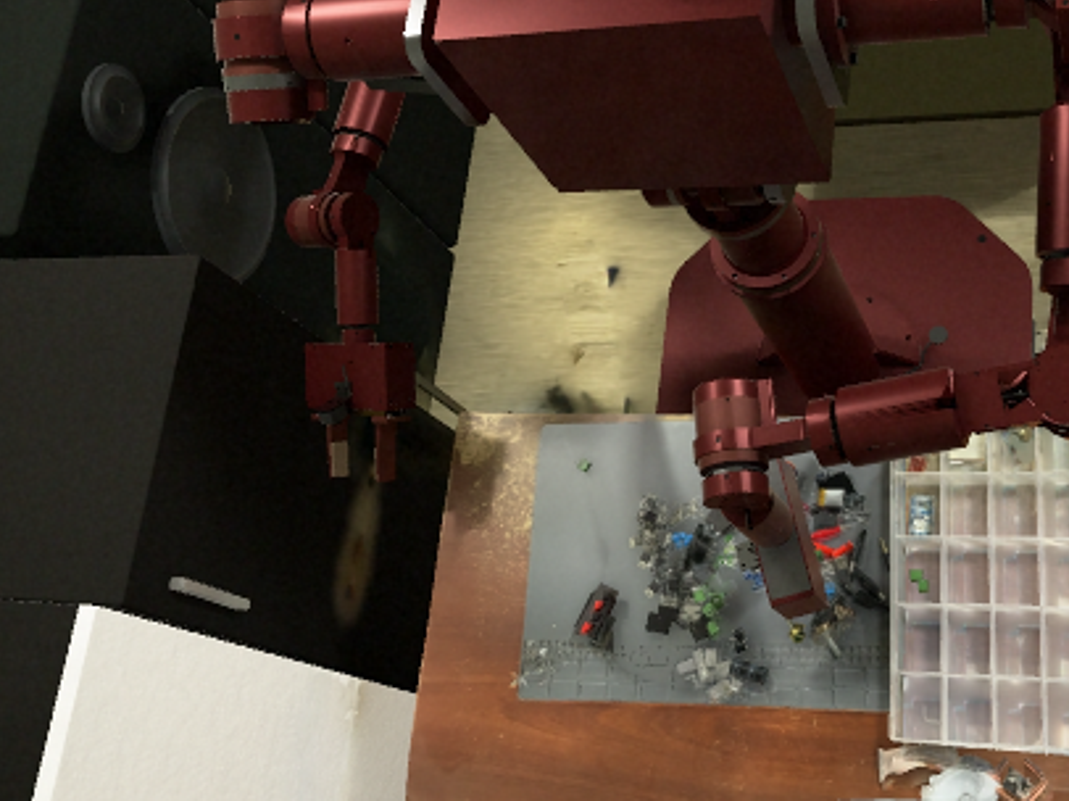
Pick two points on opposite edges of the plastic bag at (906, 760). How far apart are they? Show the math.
Actual span ≈ 7.8 cm
Opposite edges: (879, 764), (957, 753)
Span in the image = √((957 - 879)² + (764 - 753)²) = 79 px
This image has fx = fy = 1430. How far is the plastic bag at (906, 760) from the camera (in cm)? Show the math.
Distance = focal length × actual span / span in the image = 1430 × 7.8 / 79 = 141.2 cm
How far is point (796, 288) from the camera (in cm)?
171.0
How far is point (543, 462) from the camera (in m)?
1.666
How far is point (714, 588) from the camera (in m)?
1.550
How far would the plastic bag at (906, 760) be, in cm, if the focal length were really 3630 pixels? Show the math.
Distance = focal length × actual span / span in the image = 3630 × 7.8 / 79 = 358.4 cm
